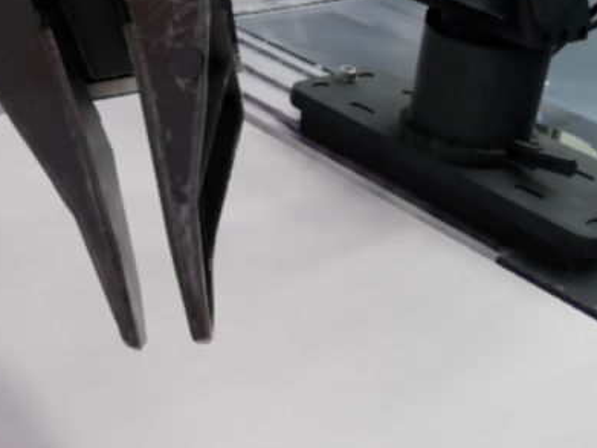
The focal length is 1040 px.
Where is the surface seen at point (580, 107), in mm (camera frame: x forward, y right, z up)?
(652, 174, 72)

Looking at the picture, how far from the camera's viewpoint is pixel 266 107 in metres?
0.614

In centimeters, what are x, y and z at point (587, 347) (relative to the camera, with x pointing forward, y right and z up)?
(41.5, 11.4, -4.9)

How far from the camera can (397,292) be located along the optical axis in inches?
17.18

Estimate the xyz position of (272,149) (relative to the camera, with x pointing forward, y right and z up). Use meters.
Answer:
(0.552, -0.014, 0.039)

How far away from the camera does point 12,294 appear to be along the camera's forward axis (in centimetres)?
40.3

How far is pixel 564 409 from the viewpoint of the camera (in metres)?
0.378

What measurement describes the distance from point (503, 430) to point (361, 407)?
50 millimetres

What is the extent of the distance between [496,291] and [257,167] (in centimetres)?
14.6

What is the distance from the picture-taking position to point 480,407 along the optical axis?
0.373 meters

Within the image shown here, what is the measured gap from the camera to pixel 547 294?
44.9 centimetres

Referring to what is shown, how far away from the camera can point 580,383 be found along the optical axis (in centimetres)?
39.3

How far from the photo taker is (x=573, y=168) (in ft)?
1.570

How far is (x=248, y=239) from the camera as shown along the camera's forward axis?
0.463m
